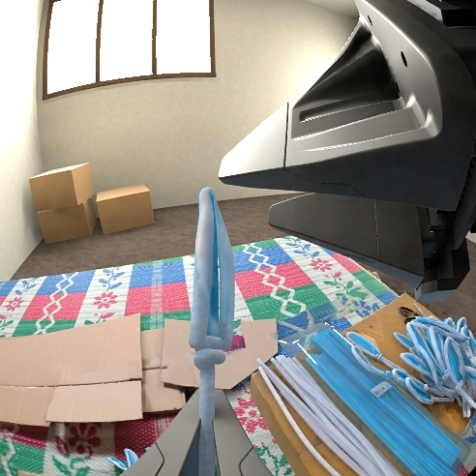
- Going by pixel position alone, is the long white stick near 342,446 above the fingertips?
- No
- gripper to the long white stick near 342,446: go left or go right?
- Right
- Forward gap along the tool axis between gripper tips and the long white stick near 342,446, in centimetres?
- About 6.6 cm
